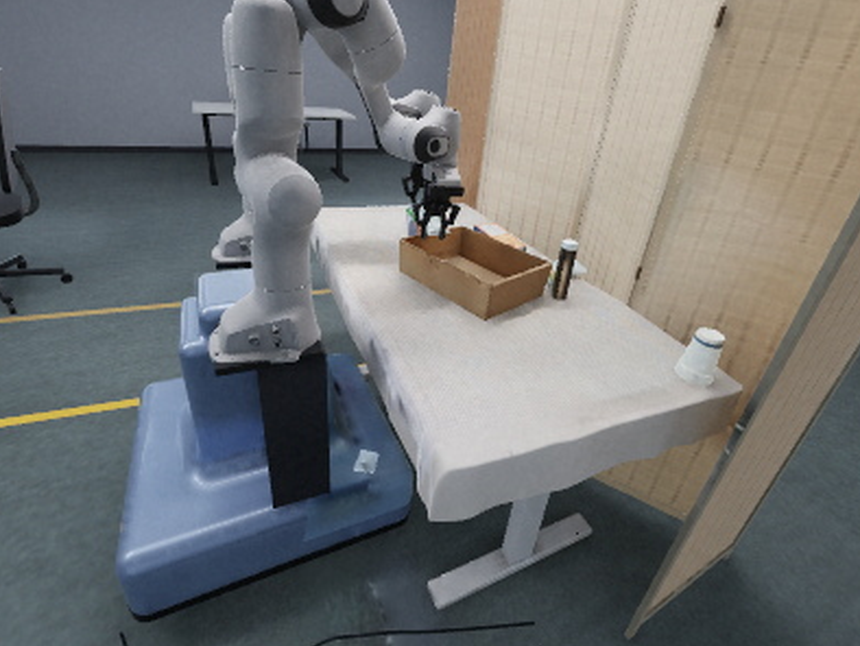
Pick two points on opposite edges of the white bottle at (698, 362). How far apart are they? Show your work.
Physical span: about 9.3 cm
Edges: (691, 381), (707, 342)
Span in the image = sqrt((707 - 691)^2 + (381 - 342)^2) = 42 px
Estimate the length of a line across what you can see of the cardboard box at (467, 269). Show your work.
Physical span: about 42.5 cm
Edges: (399, 241), (535, 298)
Span in the image = sqrt((535 - 399)^2 + (298 - 241)^2) = 147 px
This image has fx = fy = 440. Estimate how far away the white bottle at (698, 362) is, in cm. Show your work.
Depth = focal length * physical span / span in the image = 440 * 9.3 / 42 = 97.4 cm
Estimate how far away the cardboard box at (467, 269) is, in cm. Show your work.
Depth = focal length * physical span / span in the image = 440 * 42.5 / 147 = 127.2 cm
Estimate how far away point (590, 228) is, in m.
1.603
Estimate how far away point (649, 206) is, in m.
1.209
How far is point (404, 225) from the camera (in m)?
1.718
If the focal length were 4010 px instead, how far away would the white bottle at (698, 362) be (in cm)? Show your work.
Depth = focal length * physical span / span in the image = 4010 * 9.3 / 42 = 887.9 cm
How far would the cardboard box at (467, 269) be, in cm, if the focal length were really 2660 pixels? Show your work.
Depth = focal length * physical span / span in the image = 2660 * 42.5 / 147 = 769.0 cm
